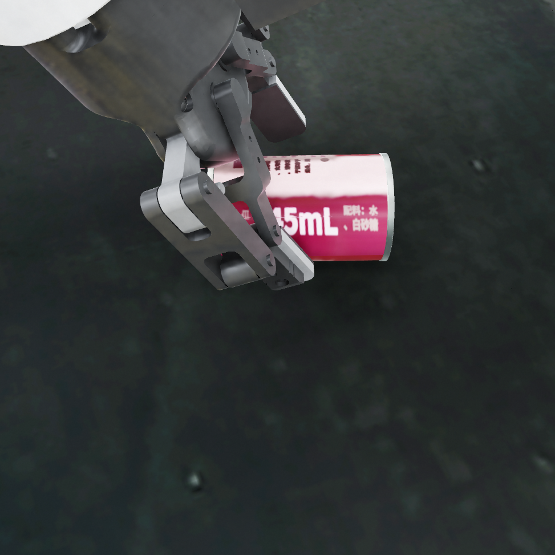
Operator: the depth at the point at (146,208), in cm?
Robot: 26.4 cm.
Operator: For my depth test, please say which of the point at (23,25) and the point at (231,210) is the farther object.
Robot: The point at (231,210).
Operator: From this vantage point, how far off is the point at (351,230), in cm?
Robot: 35.4 cm.
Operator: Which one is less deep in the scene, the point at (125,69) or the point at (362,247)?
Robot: The point at (125,69).
